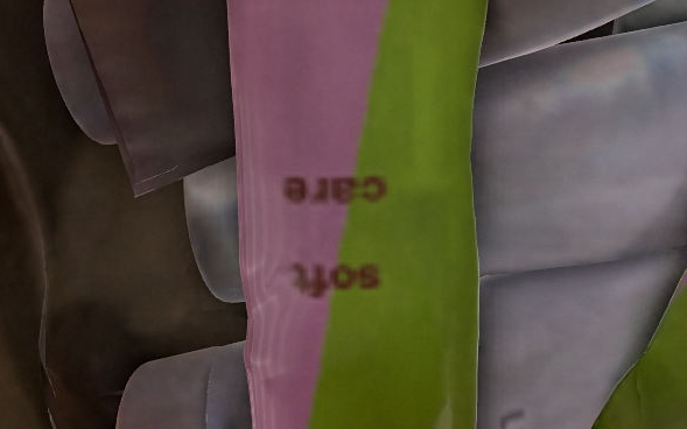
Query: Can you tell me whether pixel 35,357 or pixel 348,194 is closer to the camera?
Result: pixel 348,194
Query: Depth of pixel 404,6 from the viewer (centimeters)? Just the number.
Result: 6.5
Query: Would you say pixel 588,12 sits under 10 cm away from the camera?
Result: yes
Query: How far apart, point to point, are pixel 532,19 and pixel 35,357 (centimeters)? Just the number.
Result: 11.3
